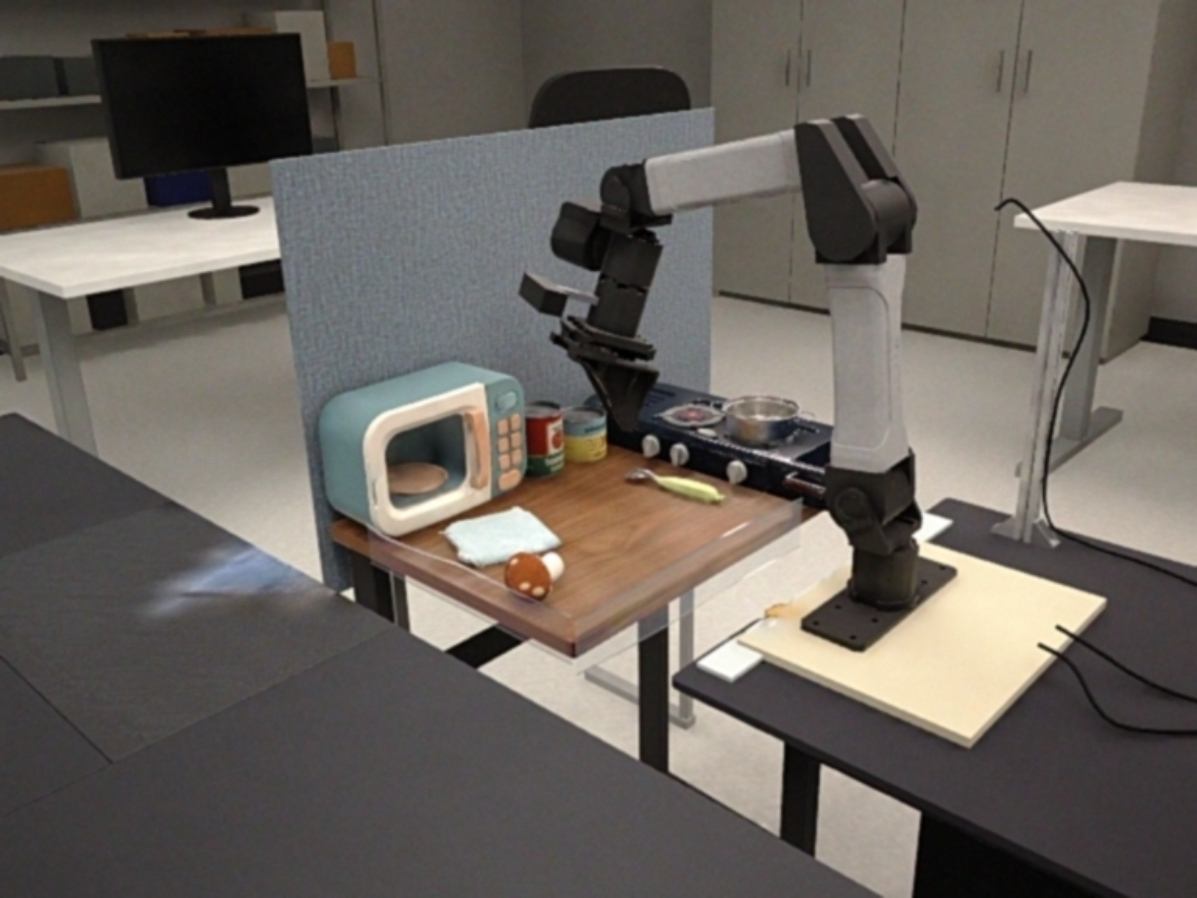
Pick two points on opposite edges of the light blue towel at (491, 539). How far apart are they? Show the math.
Actual size ≈ 10.6 cm
Endpoints: (456, 548), (545, 526)
Size in the image = √((545 − 456)² + (548 − 526)²) = 92 px
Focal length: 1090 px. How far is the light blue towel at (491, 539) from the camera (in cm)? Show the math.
Distance from the camera = focal length × actual size ÷ size in the image = 1090 × 10.6 ÷ 92 = 125.6 cm
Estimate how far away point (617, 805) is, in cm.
74.8
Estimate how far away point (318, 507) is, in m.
1.29
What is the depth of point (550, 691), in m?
2.15
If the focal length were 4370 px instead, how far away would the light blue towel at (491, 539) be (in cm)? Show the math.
Distance from the camera = focal length × actual size ÷ size in the image = 4370 × 10.6 ÷ 92 = 503.5 cm
